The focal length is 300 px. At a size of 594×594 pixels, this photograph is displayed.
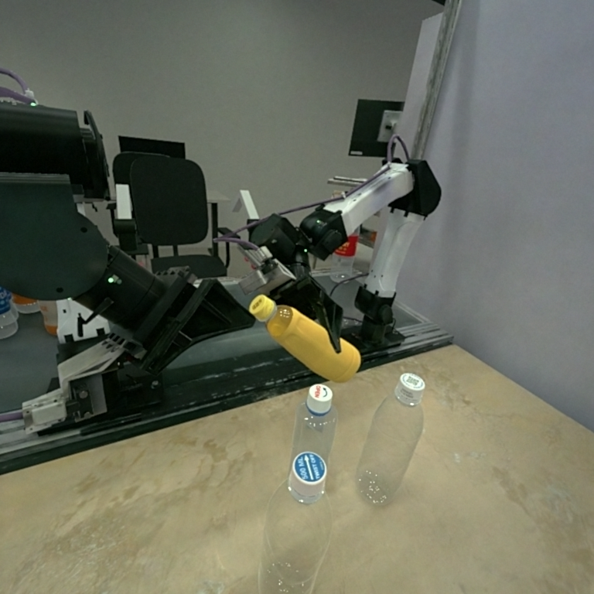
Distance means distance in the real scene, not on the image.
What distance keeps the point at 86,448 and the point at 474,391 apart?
0.775 m

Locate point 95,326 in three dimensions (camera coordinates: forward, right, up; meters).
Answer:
(0.443, -0.302, -0.043)

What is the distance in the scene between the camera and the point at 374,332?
2.456ft

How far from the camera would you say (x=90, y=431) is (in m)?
0.496

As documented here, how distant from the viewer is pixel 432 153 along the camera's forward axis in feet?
2.943

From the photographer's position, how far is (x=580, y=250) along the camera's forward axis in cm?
61.3

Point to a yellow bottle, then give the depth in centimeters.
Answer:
[321,358], 44.9 centimeters

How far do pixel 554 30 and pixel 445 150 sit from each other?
29.5 cm

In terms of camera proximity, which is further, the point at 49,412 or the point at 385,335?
the point at 385,335

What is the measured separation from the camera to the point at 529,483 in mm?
486

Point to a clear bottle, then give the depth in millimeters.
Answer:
[284, 558], 254 millimeters

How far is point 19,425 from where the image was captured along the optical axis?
0.491 meters

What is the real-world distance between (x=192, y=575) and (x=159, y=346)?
293 millimetres

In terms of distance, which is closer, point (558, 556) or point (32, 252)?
point (32, 252)

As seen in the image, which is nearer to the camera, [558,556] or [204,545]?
[204,545]

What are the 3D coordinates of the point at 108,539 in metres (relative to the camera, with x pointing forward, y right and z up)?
(0.364, -0.232, -0.298)

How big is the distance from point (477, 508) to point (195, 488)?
1.373 feet

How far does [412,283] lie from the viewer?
101.9cm

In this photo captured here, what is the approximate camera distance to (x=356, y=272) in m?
1.338
